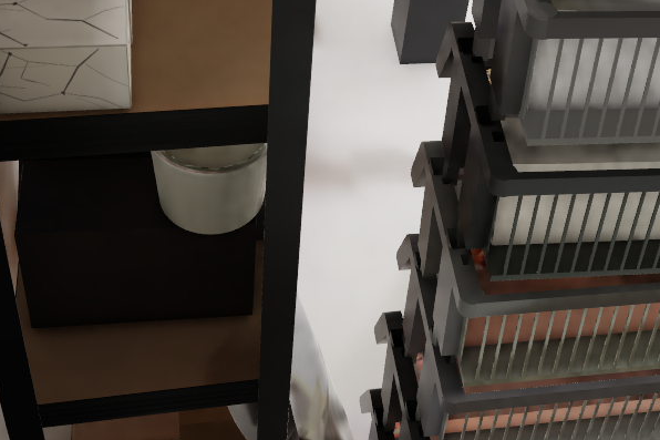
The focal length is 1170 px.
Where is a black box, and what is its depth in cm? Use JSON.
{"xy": [160, 267], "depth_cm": 132.4}
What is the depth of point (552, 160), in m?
1.295
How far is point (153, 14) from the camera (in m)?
1.108
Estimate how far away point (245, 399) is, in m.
1.386
